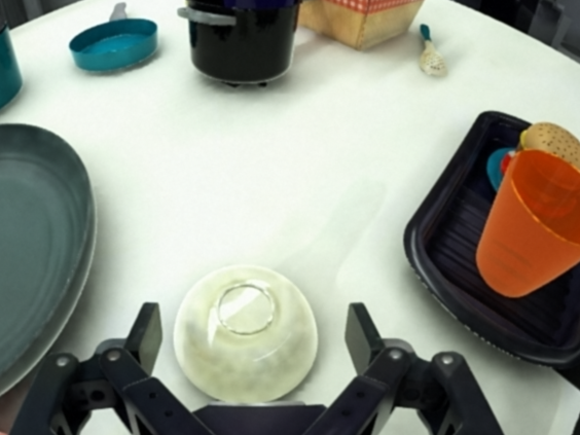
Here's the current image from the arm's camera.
Ignoring sideways offset, the skimmer is ahead of the fingertips along the gripper's axis by 12 inches.
Only counting the approach direction, the black pot located at 219,52 is forward of the fingertip plane by 8 inches.
In the eye-in-hand camera, the up/down gap between the gripper's aim and the skimmer is 6 inches up.
